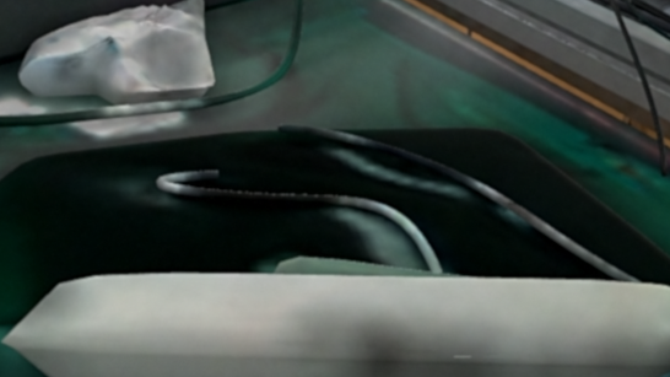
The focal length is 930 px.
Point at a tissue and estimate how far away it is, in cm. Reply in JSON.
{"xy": [161, 58], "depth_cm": 49.6}
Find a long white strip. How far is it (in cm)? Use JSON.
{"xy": [273, 314], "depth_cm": 31.6}
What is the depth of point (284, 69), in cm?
52.3
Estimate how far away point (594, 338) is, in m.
0.324
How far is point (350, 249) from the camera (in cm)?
38.9
